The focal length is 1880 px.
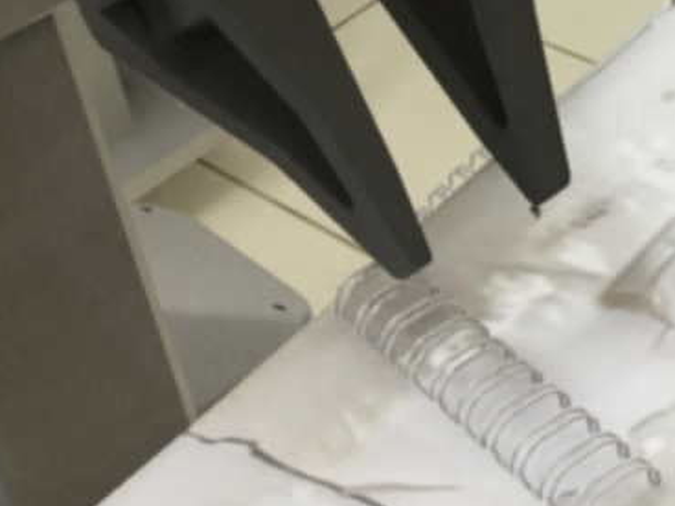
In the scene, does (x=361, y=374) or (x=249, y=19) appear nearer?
(x=249, y=19)

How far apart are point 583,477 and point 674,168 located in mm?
89

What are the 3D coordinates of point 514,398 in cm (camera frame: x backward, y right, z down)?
(-33.6, 3.2, 2.6)

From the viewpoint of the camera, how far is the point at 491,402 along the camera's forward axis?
0.349m

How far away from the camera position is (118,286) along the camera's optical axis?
103.4 centimetres

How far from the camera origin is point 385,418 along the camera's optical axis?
352 mm

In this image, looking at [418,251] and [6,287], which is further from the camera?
[6,287]

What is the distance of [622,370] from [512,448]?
0.089 ft

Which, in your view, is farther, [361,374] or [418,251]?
[361,374]

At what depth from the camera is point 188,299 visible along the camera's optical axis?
1325mm

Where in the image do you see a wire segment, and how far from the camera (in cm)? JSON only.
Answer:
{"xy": [620, 442], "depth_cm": 32.6}

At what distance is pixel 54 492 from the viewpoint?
1068mm

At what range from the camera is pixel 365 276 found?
371 mm

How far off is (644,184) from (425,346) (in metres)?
0.069

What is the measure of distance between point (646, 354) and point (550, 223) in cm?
4.6

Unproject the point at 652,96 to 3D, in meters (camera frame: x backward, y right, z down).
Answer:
(-0.414, 0.070, -0.035)

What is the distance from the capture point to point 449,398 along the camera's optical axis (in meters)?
0.352

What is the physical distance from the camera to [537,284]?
0.373m
